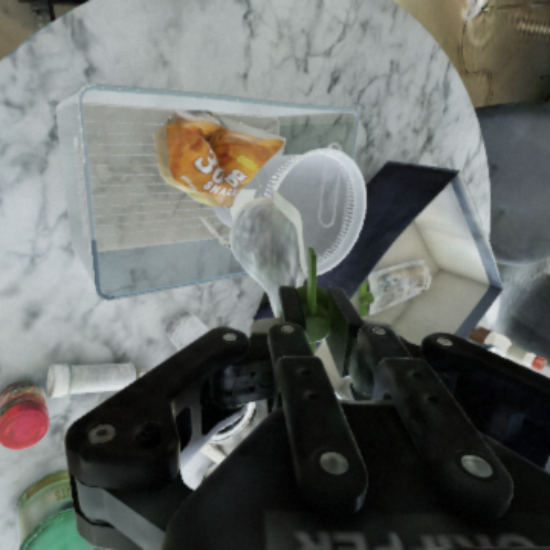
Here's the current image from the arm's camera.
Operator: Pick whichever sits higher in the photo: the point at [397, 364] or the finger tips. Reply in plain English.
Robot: In the photo, the finger tips appear higher than the point at [397, 364].
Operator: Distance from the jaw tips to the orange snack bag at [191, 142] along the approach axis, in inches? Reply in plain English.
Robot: Along the tool axis, the orange snack bag at [191, 142] sits beyond the tool tip by 8.5 in.
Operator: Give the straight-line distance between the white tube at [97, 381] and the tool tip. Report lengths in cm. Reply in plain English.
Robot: Distance from the claw tips to the white tube at [97, 381] is estimated at 32.9 cm.
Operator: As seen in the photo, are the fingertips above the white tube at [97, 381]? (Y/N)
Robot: Y.
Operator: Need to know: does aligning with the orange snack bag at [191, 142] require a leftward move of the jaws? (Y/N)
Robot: Y
